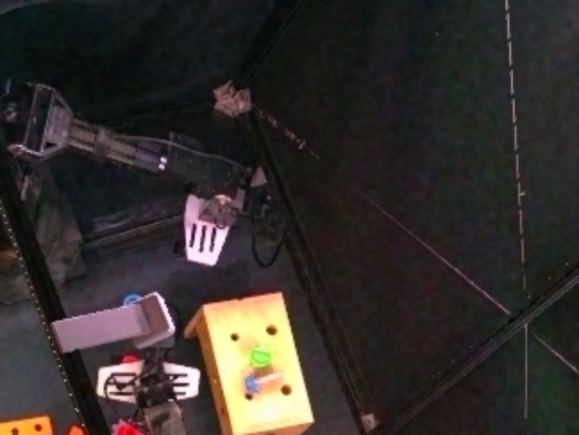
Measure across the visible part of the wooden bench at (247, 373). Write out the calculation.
True span ≈ 13.6 cm
Edges: (210, 383), (298, 361)
Span in pixels = √((298 - 210)² + (383 - 361)²) = 91 px
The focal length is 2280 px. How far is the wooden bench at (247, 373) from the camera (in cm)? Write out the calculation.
Distance from the camera = focal length · true span / span in pixels = 2280 · 13.6 / 91 = 340.7 cm
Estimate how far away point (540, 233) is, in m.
2.851
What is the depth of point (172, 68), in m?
3.425
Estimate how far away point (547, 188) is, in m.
2.800
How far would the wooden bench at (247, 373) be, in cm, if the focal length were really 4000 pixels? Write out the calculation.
Distance from the camera = focal length · true span / span in pixels = 4000 · 13.6 / 91 = 597.8 cm
